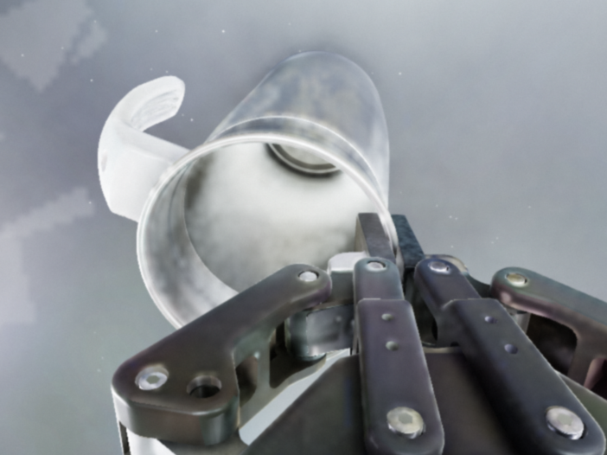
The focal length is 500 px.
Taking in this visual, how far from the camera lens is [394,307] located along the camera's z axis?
105 mm

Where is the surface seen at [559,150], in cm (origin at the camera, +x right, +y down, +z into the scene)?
(19.8, -6.0, 38.2)

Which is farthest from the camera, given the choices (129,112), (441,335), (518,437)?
(129,112)

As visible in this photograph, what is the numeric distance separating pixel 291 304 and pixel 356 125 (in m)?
0.10

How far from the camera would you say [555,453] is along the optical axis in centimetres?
7.4

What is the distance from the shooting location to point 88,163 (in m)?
0.41

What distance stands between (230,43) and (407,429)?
345mm

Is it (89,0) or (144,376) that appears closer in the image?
(144,376)

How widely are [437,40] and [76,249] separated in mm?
350

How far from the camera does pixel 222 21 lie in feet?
1.19

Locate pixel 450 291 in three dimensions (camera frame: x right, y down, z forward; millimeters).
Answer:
(36, 16, 119)

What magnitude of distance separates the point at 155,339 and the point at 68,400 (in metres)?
0.13

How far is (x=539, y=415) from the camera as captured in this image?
0.08 meters

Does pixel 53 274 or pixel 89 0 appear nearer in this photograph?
pixel 89 0

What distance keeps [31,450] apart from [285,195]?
17.78 inches

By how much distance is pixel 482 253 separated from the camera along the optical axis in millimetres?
421

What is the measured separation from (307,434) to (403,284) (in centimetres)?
6.8

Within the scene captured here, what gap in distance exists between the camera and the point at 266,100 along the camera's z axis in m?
0.20

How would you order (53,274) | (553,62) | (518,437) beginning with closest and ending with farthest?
(518,437)
(553,62)
(53,274)

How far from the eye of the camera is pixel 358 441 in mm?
81

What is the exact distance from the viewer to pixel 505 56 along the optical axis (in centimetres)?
35.8

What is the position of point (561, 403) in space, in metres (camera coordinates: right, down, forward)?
(0.043, 0.029, 0.082)

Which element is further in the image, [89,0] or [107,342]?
[107,342]
